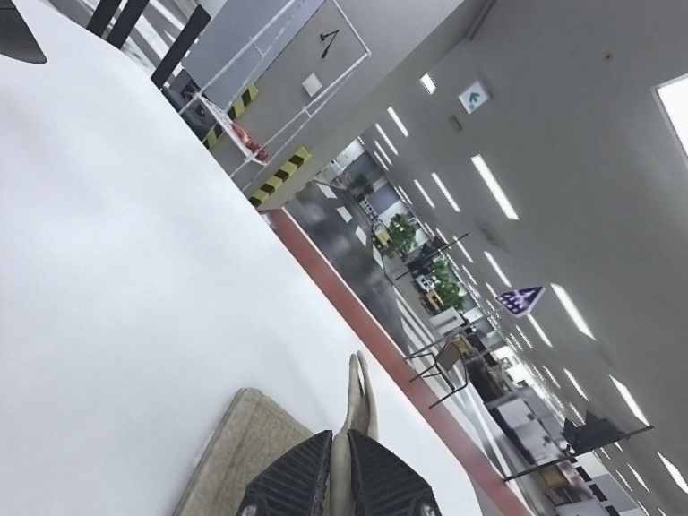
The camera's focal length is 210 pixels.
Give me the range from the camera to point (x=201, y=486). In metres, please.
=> As far as I can tell, point (x=201, y=486) is 0.141 m from the camera.
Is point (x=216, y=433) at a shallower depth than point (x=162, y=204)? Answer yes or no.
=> Yes.
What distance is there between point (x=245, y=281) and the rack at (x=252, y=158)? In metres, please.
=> Point (x=245, y=281) and the rack at (x=252, y=158) are 1.586 m apart.
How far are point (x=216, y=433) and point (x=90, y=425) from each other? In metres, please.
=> Point (x=216, y=433) and point (x=90, y=425) are 0.076 m apart.
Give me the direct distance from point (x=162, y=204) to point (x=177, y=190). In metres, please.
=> The vector from point (x=162, y=204) to point (x=177, y=190) has a length of 0.048 m.
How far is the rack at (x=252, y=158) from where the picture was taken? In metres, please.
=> The camera is separated from the rack at (x=252, y=158) by 1.585 m.
